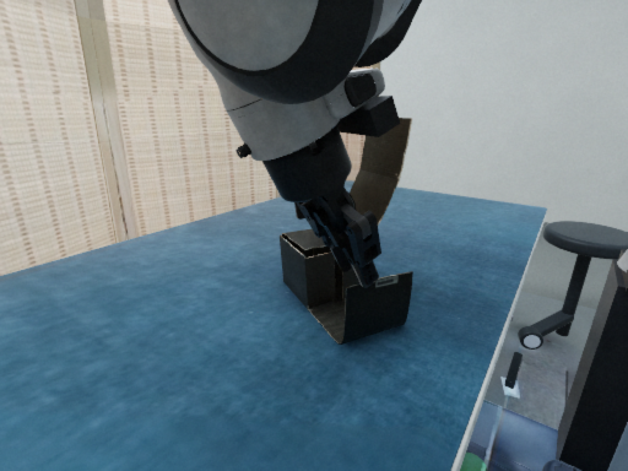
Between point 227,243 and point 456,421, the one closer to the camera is point 456,421.
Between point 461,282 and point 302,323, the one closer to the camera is point 302,323.
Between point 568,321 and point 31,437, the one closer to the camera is point 31,437.
